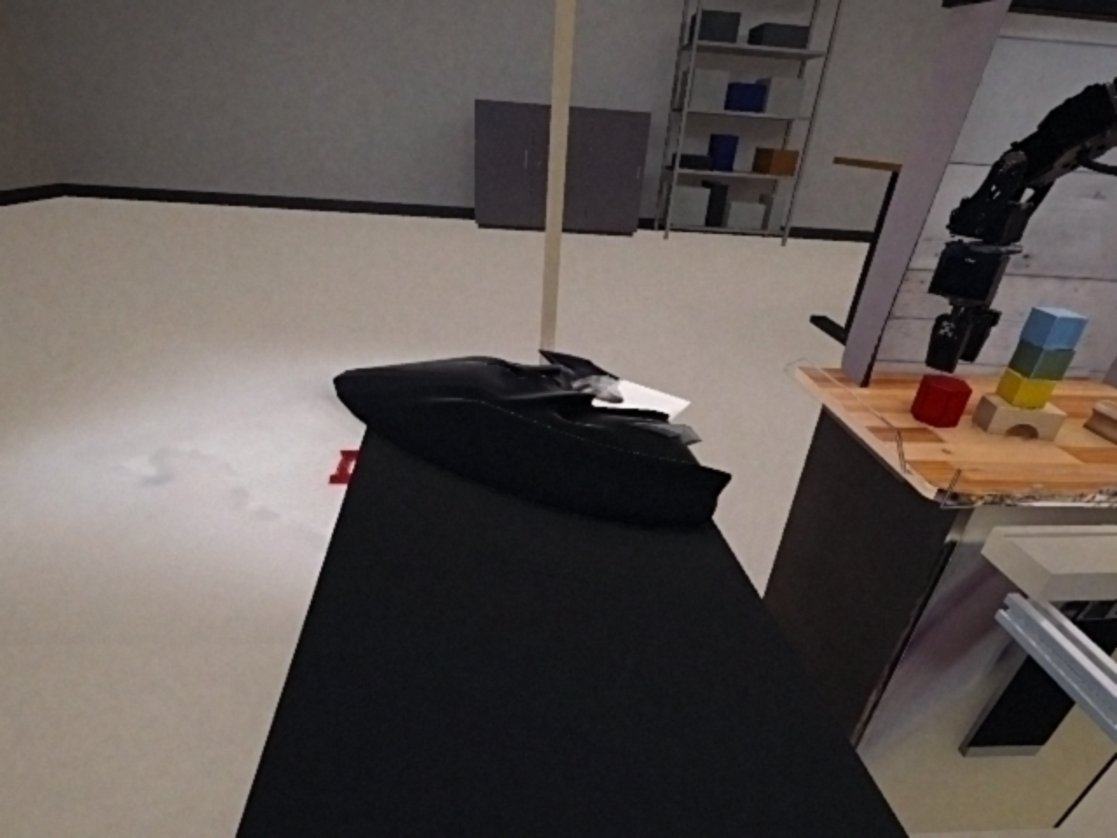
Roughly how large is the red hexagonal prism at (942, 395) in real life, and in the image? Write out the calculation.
Actual size ≈ 5.2 cm
Edges: (931, 425), (950, 377)
Size in the image = √((950 - 931)² + (425 - 377)²) = 52 px
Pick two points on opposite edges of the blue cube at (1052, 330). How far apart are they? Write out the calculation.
Actual size ≈ 4.1 cm
Edges: (1044, 349), (1062, 309)
Size in the image = √((1062 - 1044)² + (349 - 309)²) = 44 px
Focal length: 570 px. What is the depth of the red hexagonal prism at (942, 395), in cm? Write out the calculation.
Depth = focal length × actual size / size in the image = 570 × 5.2 / 52 = 57.0 cm
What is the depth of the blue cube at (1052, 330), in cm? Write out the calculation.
Depth = focal length × actual size / size in the image = 570 × 4.1 / 44 = 53.1 cm
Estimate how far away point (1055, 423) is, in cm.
52.9
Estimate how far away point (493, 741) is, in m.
0.267
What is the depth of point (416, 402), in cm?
52.4
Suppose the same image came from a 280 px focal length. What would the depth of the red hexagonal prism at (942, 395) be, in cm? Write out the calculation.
Depth = focal length × actual size / size in the image = 280 × 5.2 / 52 = 28.0 cm
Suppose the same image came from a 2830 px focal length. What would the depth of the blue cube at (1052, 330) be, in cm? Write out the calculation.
Depth = focal length × actual size / size in the image = 2830 × 4.1 / 44 = 263.7 cm
